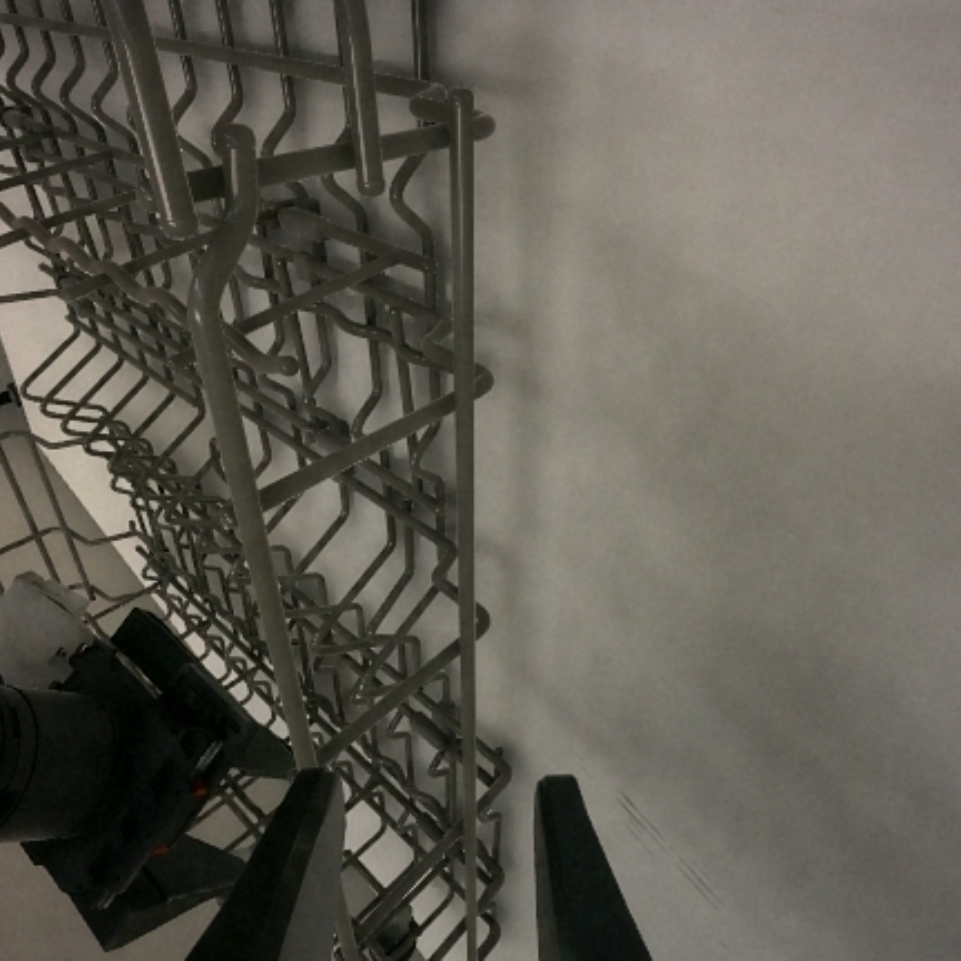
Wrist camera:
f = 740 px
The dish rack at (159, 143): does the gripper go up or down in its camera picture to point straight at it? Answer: up
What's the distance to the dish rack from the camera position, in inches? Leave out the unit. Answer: 3.8
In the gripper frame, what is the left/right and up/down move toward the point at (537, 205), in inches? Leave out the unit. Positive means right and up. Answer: 0.7, 3.6
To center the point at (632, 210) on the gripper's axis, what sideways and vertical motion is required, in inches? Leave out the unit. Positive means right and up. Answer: 1.5, 3.6
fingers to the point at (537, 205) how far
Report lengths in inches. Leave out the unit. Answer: 5.4
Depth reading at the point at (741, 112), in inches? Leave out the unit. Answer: 5.3
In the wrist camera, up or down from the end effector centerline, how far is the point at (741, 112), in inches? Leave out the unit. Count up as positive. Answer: 4.3
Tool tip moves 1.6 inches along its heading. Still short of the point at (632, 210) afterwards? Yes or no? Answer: Yes
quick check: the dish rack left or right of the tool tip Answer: left
